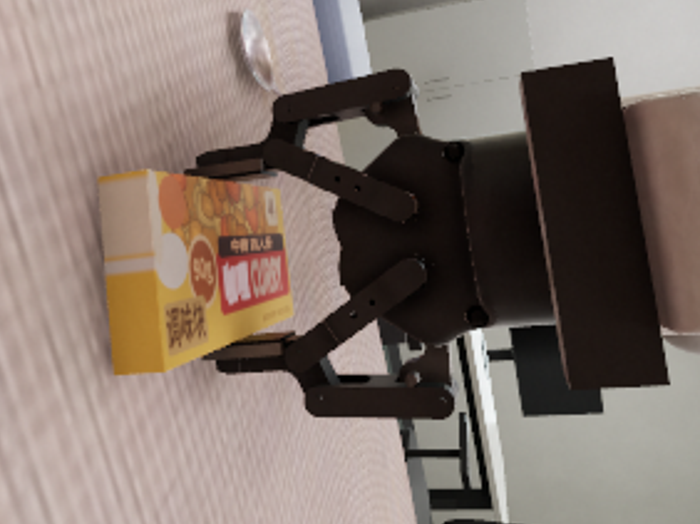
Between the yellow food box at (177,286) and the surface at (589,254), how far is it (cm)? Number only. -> 13.8
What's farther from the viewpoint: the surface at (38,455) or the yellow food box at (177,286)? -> yellow food box at (177,286)
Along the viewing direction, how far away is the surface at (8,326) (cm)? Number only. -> 19.5
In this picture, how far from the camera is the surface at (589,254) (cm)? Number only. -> 20.2
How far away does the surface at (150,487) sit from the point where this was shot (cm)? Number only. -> 26.6
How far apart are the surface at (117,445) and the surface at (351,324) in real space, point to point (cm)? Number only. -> 9.5
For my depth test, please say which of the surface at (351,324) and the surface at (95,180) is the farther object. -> surface at (351,324)
